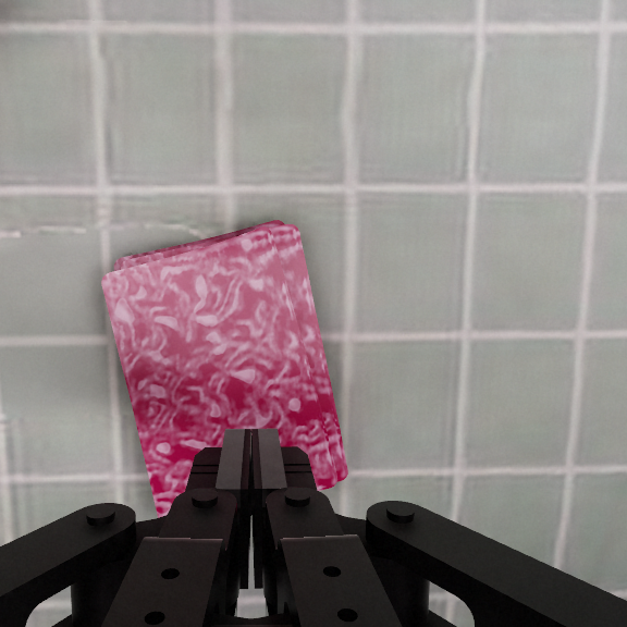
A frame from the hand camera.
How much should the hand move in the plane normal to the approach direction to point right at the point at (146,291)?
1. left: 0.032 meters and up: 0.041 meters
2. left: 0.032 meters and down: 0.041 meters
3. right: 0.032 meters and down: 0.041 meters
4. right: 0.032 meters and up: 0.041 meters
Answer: 1.
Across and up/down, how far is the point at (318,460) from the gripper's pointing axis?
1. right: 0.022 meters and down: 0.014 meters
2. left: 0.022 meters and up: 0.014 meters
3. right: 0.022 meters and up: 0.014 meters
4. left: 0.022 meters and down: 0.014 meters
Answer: 1.
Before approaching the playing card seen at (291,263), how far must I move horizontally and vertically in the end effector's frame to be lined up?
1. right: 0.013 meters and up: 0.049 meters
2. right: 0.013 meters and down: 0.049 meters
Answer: 1.
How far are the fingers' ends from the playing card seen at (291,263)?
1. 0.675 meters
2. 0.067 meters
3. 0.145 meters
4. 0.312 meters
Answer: 2.
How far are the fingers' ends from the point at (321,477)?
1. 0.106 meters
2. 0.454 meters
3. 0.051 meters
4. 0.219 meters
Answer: 3.
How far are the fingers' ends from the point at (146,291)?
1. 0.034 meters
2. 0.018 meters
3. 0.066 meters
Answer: 3.
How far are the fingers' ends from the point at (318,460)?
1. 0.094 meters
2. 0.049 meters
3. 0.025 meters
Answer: 2.
